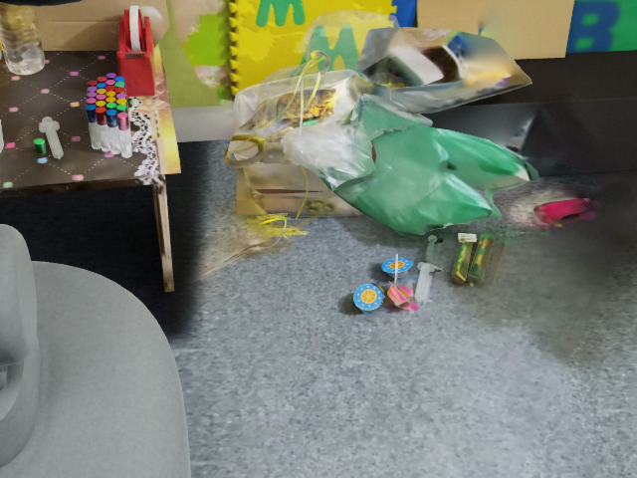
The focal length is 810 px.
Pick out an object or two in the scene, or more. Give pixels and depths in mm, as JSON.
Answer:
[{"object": "green plastic bag", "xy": [462, 188], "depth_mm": 1469}, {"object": "red tape dispenser", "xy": [140, 74], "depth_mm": 1371}, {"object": "syringe", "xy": [431, 268], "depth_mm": 1480}, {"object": "blue jelly cup", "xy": [373, 293], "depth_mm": 1404}, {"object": "green yellow packet", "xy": [463, 264], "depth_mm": 1467}]

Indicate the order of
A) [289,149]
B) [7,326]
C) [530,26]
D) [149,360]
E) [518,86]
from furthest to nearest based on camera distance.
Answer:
[530,26] > [518,86] > [289,149] > [149,360] > [7,326]

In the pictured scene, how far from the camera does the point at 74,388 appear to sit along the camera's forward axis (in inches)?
36.57

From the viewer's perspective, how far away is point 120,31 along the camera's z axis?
141.4cm

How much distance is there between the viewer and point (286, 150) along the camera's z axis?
1.408 meters

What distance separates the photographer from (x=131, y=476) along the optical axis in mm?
860

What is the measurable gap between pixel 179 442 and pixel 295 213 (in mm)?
718

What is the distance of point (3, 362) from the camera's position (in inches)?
31.32

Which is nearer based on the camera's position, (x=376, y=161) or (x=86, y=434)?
(x=86, y=434)

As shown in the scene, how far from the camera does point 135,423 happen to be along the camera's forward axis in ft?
2.977

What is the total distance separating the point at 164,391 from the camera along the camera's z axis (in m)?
0.962

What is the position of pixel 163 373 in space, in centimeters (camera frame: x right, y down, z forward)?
(-18.8, 16.4, 98.3)

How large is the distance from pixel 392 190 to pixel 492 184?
0.626ft

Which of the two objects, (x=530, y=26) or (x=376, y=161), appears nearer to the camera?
(x=376, y=161)

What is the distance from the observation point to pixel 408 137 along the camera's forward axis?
147.8 cm

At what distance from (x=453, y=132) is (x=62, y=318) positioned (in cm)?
78.7

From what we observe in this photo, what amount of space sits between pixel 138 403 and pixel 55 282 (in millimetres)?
231

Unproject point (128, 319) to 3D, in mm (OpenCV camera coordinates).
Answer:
(-241, 102, 1026)
